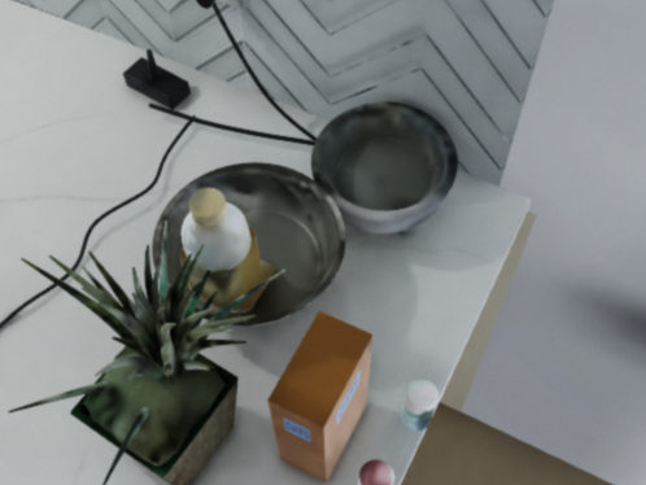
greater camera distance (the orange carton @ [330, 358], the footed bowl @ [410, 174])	footed bowl
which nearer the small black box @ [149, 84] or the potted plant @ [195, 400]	potted plant
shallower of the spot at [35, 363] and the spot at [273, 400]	spot at [273, 400]
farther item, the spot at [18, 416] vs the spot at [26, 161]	spot at [26, 161]
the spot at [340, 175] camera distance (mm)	1164
